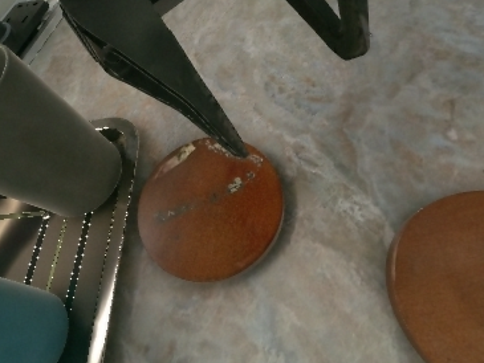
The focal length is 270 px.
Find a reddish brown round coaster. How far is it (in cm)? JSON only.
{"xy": [212, 240], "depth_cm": 17.8}
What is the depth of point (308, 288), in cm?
16.1
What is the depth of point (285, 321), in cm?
15.7
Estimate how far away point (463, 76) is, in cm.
19.6
